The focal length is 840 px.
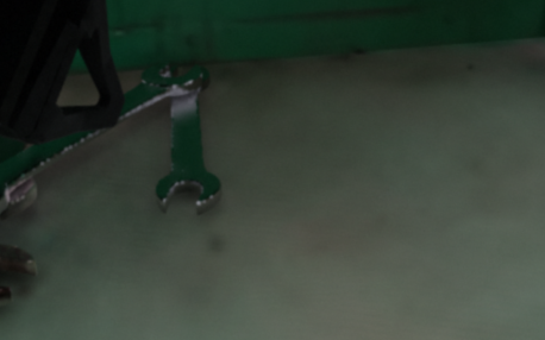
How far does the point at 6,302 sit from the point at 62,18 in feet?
0.340

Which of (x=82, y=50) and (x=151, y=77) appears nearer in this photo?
(x=82, y=50)

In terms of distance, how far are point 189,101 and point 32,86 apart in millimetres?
162

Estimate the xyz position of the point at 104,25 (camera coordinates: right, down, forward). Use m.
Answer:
(-0.066, -0.057, 0.328)

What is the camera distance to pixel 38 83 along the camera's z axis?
292mm

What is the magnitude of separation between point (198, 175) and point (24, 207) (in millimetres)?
76

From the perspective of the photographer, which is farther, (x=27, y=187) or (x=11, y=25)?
(x=27, y=187)

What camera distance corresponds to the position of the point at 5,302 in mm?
301

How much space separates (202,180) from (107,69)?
0.207 ft

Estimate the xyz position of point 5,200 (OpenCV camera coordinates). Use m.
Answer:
(-0.111, 0.013, 0.348)

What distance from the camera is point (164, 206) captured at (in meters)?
0.356

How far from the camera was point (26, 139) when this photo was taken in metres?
0.297

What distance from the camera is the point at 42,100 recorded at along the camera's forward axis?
0.296 m

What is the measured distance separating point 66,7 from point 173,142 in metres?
0.112

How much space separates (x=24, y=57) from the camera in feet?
0.895

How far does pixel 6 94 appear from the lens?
269mm

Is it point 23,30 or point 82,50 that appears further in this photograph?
point 82,50

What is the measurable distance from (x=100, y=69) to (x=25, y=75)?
7.2 cm

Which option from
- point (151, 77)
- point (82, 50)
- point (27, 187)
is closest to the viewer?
point (82, 50)

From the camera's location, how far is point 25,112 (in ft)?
0.953

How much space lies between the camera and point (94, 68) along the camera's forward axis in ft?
1.138

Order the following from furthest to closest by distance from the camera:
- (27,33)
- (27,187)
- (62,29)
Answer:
1. (27,187)
2. (62,29)
3. (27,33)

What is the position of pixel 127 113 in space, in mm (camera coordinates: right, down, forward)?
(-73, -28, 422)
